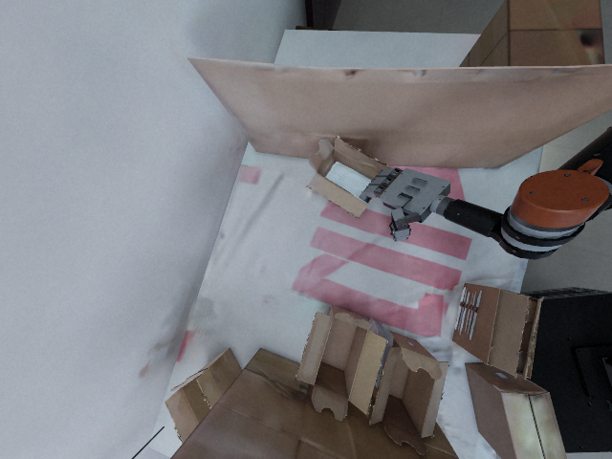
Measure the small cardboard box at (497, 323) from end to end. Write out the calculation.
True size ≈ 21.0 cm
Edge pixels: (490, 365), (504, 289)
Size in the image = sqrt((504 - 490)^2 + (365 - 289)^2) = 77 px
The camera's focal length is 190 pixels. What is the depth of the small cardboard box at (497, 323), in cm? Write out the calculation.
Depth = focal length * true size / size in the image = 190 * 21.0 / 77 = 51.8 cm
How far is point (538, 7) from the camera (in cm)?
49.6
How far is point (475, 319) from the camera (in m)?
0.59
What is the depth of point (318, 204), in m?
0.79
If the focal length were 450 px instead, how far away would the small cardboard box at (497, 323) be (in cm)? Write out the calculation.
Depth = focal length * true size / size in the image = 450 * 21.0 / 77 = 122.7 cm
